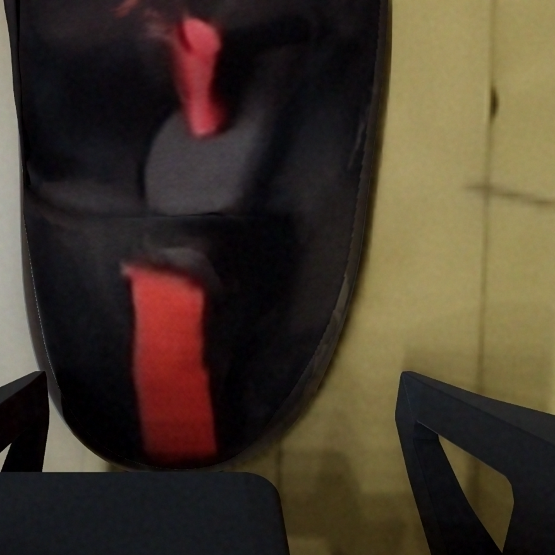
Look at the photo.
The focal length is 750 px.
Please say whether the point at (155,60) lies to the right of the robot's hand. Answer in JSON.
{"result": false}
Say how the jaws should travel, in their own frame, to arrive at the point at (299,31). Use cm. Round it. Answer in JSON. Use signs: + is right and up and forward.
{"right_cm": 2, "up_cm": 8, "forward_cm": 3}
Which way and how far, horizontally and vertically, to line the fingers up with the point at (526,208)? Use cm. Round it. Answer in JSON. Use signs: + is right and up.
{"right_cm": 10, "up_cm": 3}
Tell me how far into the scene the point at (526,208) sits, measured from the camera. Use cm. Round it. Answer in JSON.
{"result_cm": 23}
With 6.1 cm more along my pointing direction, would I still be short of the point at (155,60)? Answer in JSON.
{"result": false}
